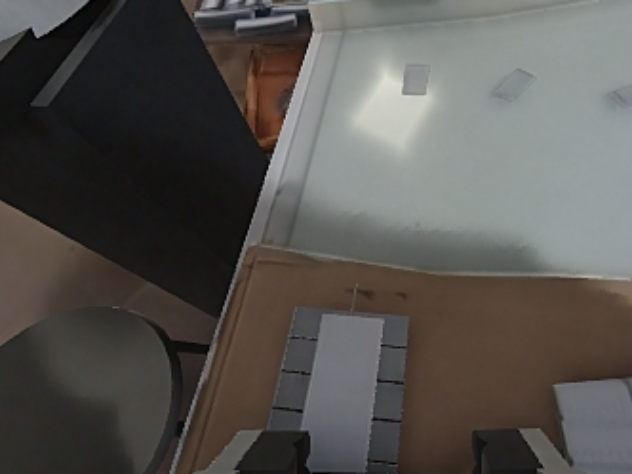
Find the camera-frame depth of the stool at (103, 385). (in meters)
Somewhere near 0.524 m.
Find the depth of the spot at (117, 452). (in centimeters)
Estimated at 48.2 cm.
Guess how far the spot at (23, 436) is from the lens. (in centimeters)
Depth: 51.9 cm.
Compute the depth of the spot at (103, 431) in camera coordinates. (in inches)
Around 19.6 in.
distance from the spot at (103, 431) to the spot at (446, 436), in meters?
Close to 0.502 m.
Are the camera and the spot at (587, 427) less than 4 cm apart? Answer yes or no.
No
